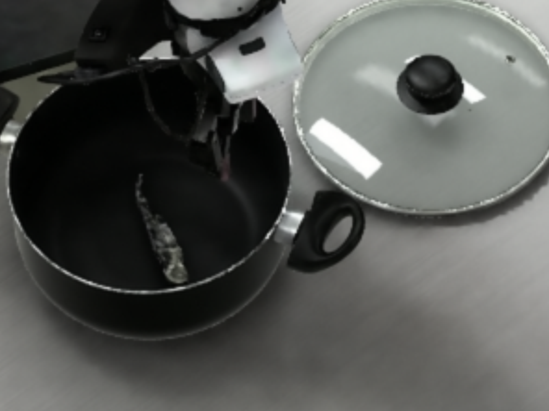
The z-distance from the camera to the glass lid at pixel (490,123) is 270 centimetres.
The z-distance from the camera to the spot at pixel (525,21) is 280 centimetres.
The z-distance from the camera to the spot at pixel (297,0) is 281 centimetres.
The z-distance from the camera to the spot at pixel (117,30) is 240 centimetres.
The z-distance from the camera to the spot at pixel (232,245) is 266 centimetres.
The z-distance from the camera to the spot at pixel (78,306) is 256 centimetres.
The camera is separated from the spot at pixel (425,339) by 261 centimetres.
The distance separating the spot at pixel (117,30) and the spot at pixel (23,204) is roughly 31 centimetres.
